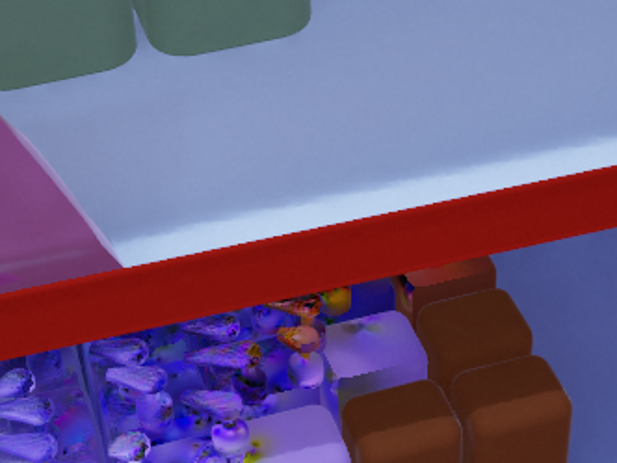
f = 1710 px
**what is distance of point (x=326, y=428) to the camera**
~120 cm

**Guess how far point (x=162, y=387) is from the lens.**
~118 cm

**Let me know the depth of point (x=394, y=291).**
~135 cm

**Work out how far point (x=450, y=294) is from the camera's viewpoint.**
~132 cm

**Estimate how far from the lens point (x=311, y=419) is.**
~121 cm

**How far is point (x=8, y=378) to point (x=394, y=291)?**
~33 cm

**How far into the scene is point (x=8, y=378), counting from the camera?**
~119 cm

